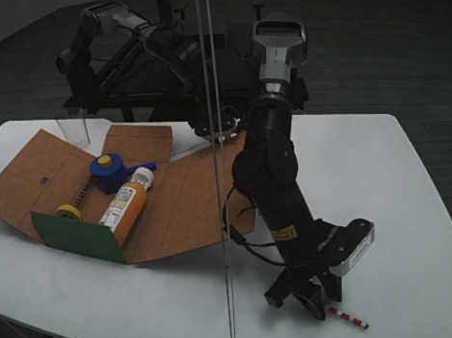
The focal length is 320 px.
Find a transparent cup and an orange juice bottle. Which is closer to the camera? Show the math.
Transparent cup: at (77, 126), depth ≈ 72.8 cm
Orange juice bottle: at (123, 212), depth ≈ 51.4 cm
Comparison: 51.4 < 72.8
Answer: orange juice bottle
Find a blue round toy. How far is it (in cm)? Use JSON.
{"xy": [111, 171], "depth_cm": 61.8}
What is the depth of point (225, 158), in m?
0.558
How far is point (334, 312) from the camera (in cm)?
35.9
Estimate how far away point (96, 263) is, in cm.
48.8
